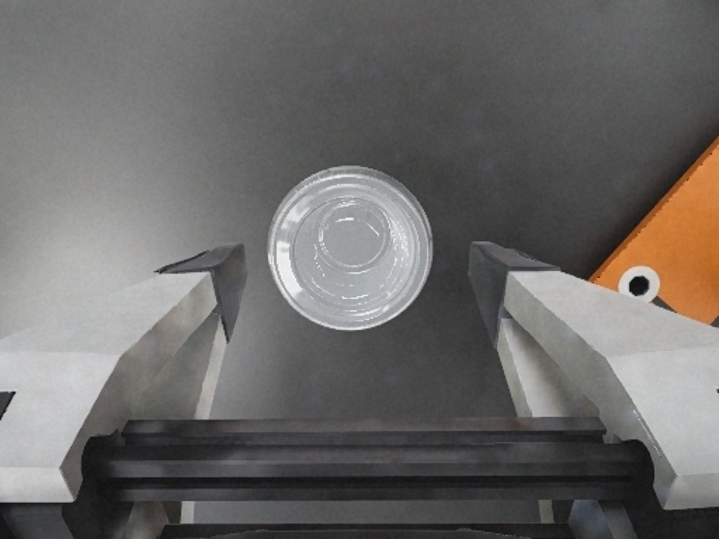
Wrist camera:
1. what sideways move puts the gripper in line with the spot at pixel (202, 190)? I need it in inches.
2.0 inches to the left.
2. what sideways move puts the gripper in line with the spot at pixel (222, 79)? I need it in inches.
1.7 inches to the left.
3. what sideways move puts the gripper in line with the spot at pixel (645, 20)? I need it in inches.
3.4 inches to the right.
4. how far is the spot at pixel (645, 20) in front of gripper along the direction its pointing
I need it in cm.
Roughly 5.9 centimetres ahead of the tips.
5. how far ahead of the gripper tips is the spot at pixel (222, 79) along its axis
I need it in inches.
Still 2.1 inches.
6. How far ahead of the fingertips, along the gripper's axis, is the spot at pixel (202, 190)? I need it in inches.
1.5 inches from the fingertips.
